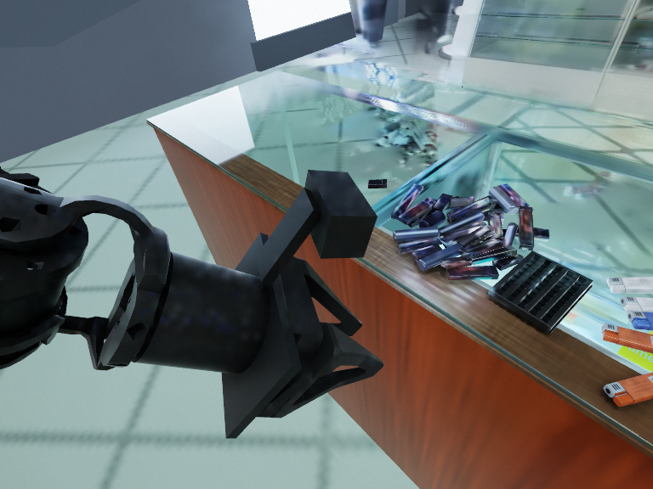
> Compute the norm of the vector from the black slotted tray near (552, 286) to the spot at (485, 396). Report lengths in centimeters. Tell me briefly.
About 21.4cm.
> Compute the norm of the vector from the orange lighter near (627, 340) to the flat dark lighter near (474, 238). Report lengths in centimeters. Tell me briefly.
About 24.1cm.
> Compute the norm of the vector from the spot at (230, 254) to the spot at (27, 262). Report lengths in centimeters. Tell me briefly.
About 134.4cm.
